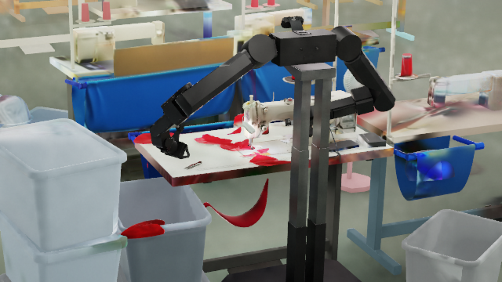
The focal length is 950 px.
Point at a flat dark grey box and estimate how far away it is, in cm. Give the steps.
Pixel: (372, 137)
Endpoints: (358, 141), (383, 139)
Apparent size = sqrt((383 - 358)**2 + (141 - 139)**2) = 25 px
Real size ~ 11.7 cm
Depth = focal length * real size / apparent size = 950 * 11.7 / 25 = 444.6 cm
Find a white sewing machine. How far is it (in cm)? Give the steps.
Pixel: (257, 114)
Endpoints: (244, 132), (290, 97)
Apparent size = sqrt((290 - 244)**2 + (132 - 97)**2) = 58 px
Real size ~ 26.9 cm
Depth = focal length * real size / apparent size = 950 * 26.9 / 58 = 440.6 cm
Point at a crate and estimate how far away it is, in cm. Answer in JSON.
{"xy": [46, 160], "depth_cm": 359.7}
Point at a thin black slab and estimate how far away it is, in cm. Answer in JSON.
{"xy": [354, 145], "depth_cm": 441.2}
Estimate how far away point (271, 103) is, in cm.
432.3
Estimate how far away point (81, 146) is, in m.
3.746
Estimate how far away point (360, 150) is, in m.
4.376
